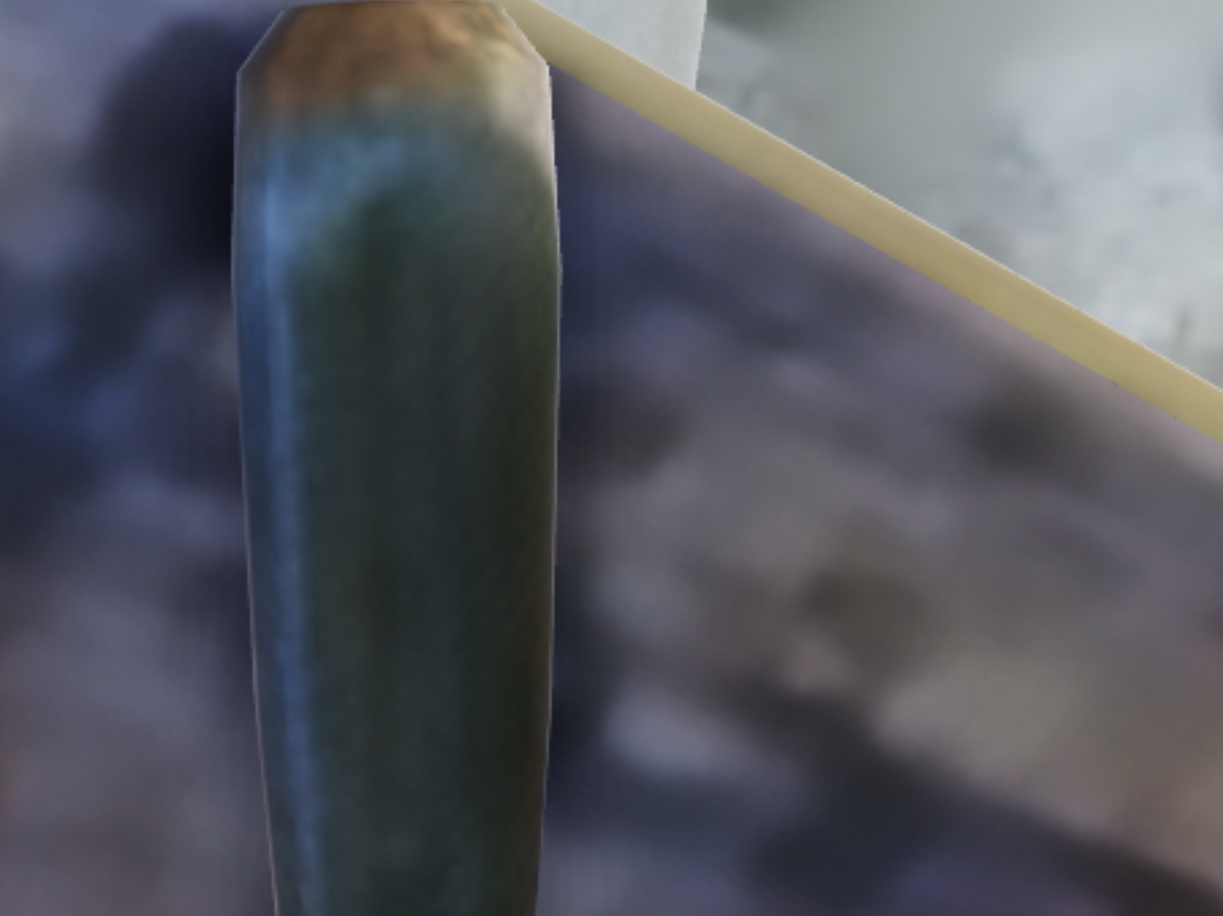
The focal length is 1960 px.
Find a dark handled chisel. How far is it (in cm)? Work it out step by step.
Pixel: (406, 814)
Opposite edges: (252, 649), (551, 649)
Size in the image = 551 − 252 = 299 px
True size ≈ 2.6 cm
Depth = focal length × true size ÷ size in the image = 1960 × 2.6 ÷ 299 = 17.0 cm
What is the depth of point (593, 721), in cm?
18.8
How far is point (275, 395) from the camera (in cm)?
16.3
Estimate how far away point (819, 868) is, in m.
0.190
